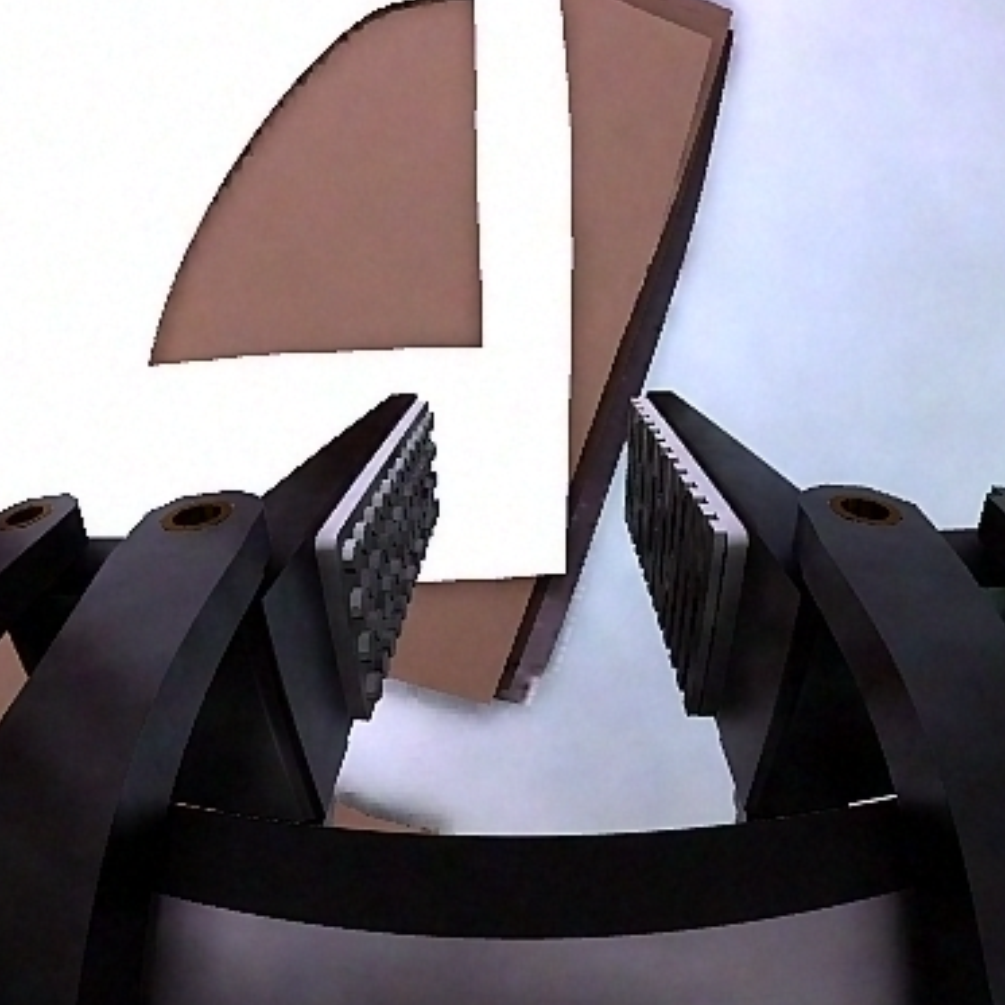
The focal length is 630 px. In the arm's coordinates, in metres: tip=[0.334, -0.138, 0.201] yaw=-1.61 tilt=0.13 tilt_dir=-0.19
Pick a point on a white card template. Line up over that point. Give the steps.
White card template: pixel (101, 192)
Going straight down, the gripper lands at: (525, 396)
Error right in the image ≈ -0.172 m
Error up in the image ≈ 0.093 m
Image right, in the arm's axes = (cos(yaw), sin(yaw)) = (cos(-1.61), sin(-1.61)) = (-0.039, -0.999)
Image up, in the arm's axes = (-sin(yaw), cos(yaw)) = (0.999, -0.039)
Move = error right × image right + error up × image up = -0.172 × (-0.039, -0.999) + 0.093 × (0.999, -0.039) = (0.100, 0.168) m
New position = tip + move = (0.334, -0.138) + (0.100, 0.168) = (0.434, 0.030) m
Distance to move = √(0.100² + 0.168²) = 0.196 m
Lined up already (within 0.02 m)? 0.196 ≥ 0.02, so no
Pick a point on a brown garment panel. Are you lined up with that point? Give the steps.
Brown garment panel: pixel (373, 168)
Going straight down, the gripper lands at: (525, 396)
Error right in the image ≈ -0.054 m
Error up in the image ≈ 0.085 m
Image right, in the arm's axes = (cos(yaw), sin(yaw)) = (cos(-1.61), sin(-1.61)) = (-0.039, -0.999)
Image up, in the arm's axes = (-sin(yaw), cos(yaw)) = (0.999, -0.039)
Move = error right × image right + error up × image up = -0.054 × (-0.039, -0.999) + 0.085 × (0.999, -0.039) = (0.087, 0.051) m
New position = tip + move = (0.334, -0.138) + (0.087, 0.051) = (0.421, -0.087) m
Distance to move = √(0.087² + 0.051²) = 0.101 m
Lined up (within 0.02 m)? 0.101 ≥ 0.02, so no
